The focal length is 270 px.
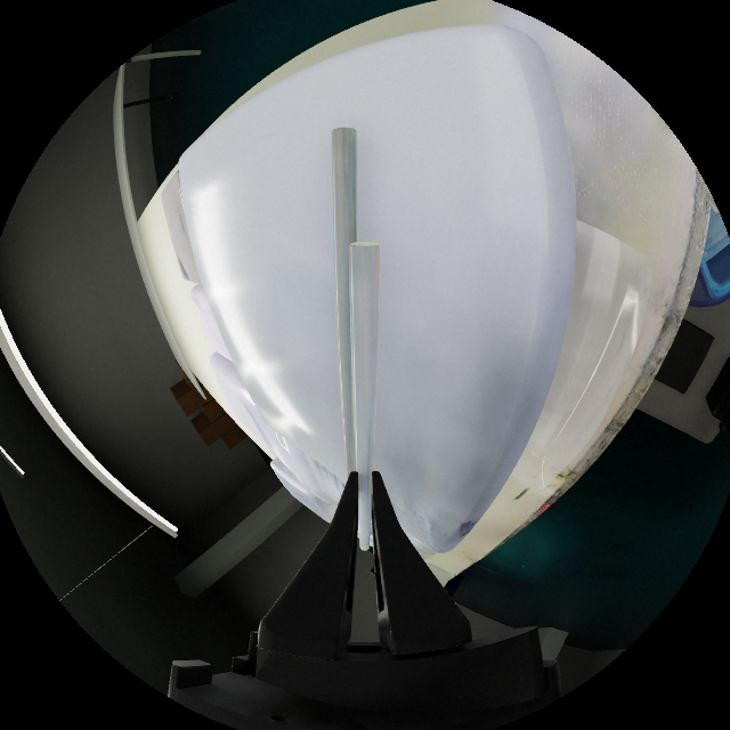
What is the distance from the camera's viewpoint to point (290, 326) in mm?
134

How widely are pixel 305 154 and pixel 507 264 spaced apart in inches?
3.17

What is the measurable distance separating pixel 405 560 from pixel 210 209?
0.628 ft

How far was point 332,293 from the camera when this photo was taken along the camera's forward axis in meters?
0.104

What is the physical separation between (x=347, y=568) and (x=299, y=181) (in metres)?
0.132

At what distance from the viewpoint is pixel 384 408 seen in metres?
0.118

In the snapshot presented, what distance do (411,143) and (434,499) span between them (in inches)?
5.90

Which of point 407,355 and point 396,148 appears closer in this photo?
point 396,148

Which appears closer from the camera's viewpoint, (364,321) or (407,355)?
(364,321)

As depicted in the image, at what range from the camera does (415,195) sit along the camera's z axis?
0.065m

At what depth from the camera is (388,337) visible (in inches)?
3.83

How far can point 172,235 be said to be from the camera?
0.484 metres

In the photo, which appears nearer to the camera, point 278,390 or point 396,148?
point 396,148

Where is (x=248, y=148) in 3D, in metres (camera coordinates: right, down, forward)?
(-0.054, -0.100, 0.086)

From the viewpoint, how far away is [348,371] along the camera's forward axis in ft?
0.335

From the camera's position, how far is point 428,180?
0.197ft

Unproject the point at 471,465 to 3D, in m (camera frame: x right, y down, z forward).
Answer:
(0.043, 0.041, 0.096)
